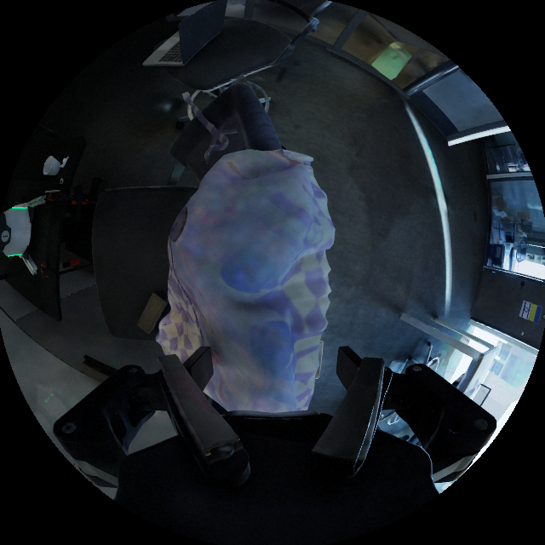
- From where the camera sits, does the spot at pixel (318,477) lie nearer than the spot at pixel (139,285)? True or false?
= True.
- how far away is the eraser located at (148,313) from the camera in this shot
Report lengths in inches. Digits only.
= 18.1
- I need the depth offset of the office chair located at (217,63) relative to the patterned cloth located at (275,263), please. Report lengths in inches. Digits only.
= 10.7
- Give the depth of the spot at pixel (329,234) relative to the camera. Report lengths in inches. Digits only.
= 4.0
- What's the z-distance of the spot at pixel (201,77) from the camera? Report lengths in inches. Digits only.
= 14.3
